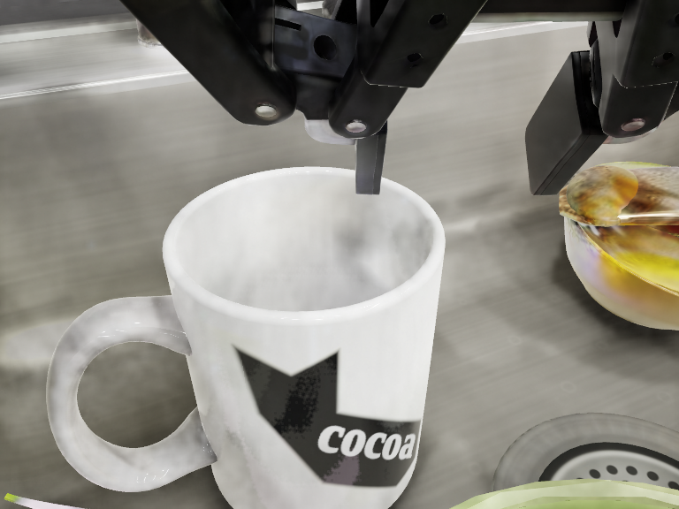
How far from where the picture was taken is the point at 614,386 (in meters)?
0.266

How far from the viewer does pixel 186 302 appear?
158 millimetres

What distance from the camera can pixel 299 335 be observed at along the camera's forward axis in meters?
0.147

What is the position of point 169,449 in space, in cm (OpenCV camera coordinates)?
(-6.1, 7.0, 20.7)

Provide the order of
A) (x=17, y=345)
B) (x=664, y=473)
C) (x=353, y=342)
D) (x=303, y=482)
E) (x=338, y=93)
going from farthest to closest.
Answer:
(x=17, y=345), (x=664, y=473), (x=303, y=482), (x=353, y=342), (x=338, y=93)

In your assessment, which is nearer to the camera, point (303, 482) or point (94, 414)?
point (303, 482)

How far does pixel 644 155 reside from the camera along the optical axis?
364 millimetres

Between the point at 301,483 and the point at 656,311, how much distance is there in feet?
0.592

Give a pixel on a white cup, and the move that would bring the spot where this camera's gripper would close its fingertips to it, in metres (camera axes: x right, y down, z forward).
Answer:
(314,411), offset (-0.039, 0.070, -0.003)

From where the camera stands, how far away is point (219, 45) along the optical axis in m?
0.094

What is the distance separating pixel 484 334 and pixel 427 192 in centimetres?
8.0

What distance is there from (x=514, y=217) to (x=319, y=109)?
243mm

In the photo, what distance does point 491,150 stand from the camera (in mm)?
310

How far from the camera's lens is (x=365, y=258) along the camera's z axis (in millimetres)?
227

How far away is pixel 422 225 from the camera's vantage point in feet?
0.625

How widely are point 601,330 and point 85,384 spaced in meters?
0.255

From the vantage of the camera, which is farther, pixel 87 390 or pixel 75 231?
pixel 87 390

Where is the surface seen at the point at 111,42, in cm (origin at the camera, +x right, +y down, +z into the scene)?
(-10.3, -9.6, 26.1)
